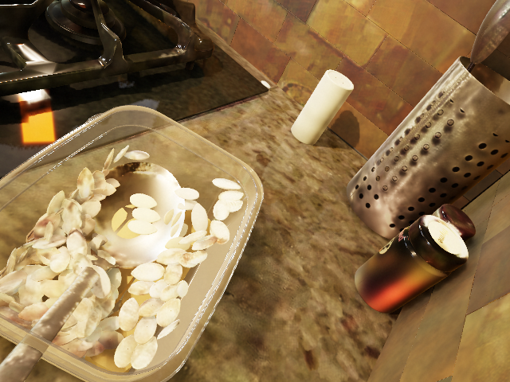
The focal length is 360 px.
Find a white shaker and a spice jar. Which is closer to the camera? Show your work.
White shaker: at (331, 99), depth ≈ 42.1 cm
Spice jar: at (385, 269), depth ≈ 30.8 cm
Comparison: 30.8 < 42.1
Answer: spice jar
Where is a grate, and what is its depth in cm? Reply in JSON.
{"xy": [14, 45], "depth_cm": 31.6}
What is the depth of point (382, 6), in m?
0.424
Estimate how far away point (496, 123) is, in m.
0.301
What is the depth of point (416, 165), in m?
0.351
